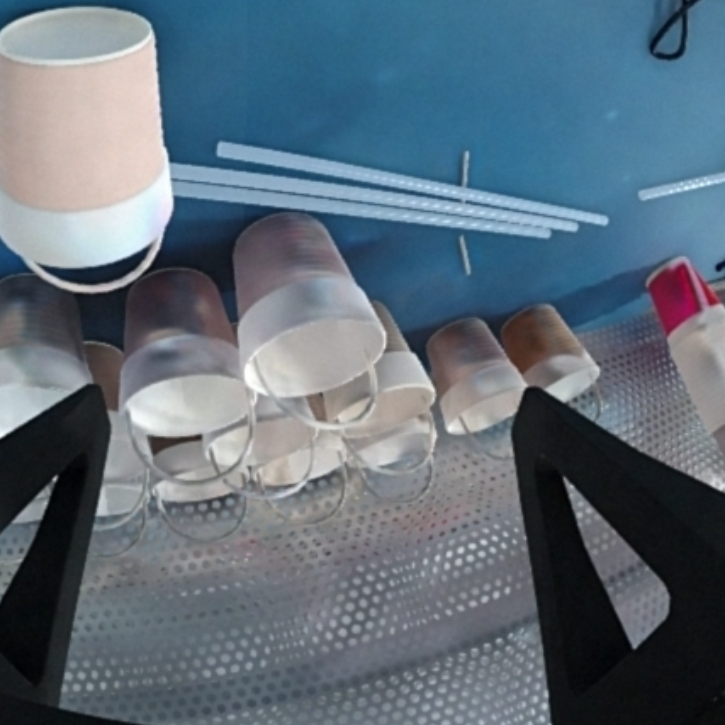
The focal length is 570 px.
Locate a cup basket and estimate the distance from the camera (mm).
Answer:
[58,172], 155 mm

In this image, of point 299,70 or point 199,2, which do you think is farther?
point 299,70

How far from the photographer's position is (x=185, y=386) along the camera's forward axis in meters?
0.332

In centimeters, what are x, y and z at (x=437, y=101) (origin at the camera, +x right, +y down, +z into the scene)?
(3.9, -12.7, 25.9)

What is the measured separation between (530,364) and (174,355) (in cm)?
30.9

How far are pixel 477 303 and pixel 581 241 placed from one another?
9.7cm

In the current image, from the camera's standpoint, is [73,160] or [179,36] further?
[179,36]

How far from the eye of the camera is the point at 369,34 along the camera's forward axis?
21.5 centimetres

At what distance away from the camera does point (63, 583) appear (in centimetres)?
9.3

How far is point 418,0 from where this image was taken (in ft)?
0.676

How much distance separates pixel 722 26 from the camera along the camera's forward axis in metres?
0.264

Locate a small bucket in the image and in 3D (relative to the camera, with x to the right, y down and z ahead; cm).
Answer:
[202, 364], at (-7.6, 0.2, 26.7)

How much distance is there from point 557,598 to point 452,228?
288mm

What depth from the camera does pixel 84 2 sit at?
160 millimetres

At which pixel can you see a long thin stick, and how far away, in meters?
(192, 174), 0.243 meters

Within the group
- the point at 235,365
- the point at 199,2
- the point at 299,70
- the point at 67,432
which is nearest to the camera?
the point at 67,432

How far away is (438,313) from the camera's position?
445 millimetres

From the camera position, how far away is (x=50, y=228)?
6.61 inches

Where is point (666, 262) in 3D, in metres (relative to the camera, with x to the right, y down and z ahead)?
(0.310, -0.089, 0.517)

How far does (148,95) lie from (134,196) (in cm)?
3.6
